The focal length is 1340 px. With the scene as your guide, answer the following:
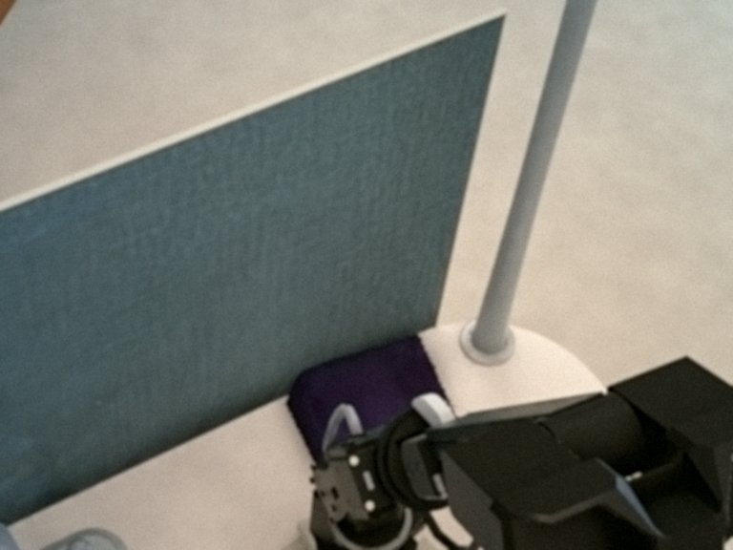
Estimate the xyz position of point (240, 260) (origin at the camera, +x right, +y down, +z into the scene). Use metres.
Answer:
(-0.076, -0.009, 0.800)

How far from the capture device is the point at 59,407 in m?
0.813

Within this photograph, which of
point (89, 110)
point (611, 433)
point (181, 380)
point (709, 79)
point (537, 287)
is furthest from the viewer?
point (709, 79)

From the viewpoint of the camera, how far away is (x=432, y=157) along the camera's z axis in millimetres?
831

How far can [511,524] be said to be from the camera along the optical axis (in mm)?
409

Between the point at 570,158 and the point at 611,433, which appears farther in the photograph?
the point at 570,158

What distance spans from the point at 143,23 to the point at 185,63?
10.5 cm

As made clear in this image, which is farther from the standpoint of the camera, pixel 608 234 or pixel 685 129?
pixel 685 129

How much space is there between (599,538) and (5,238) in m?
0.367

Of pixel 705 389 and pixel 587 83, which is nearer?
pixel 705 389

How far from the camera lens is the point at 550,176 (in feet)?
6.278

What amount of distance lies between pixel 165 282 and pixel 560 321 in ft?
3.473

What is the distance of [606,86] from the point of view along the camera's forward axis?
2.031 m

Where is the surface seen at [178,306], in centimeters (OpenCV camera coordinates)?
(-11.2, 1.9, 80.2)

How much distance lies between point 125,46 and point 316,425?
119.9 centimetres

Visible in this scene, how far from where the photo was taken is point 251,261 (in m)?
0.808

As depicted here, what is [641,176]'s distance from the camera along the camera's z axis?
6.327 feet

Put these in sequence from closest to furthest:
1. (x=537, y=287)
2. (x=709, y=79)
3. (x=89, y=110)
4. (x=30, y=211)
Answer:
1. (x=30, y=211)
2. (x=537, y=287)
3. (x=89, y=110)
4. (x=709, y=79)

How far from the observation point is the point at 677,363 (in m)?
0.478

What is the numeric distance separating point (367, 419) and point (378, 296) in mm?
87

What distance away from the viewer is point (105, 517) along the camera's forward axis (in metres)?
0.897

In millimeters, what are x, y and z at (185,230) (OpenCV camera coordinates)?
(-101, -25, 748)

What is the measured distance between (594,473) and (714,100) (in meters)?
1.707
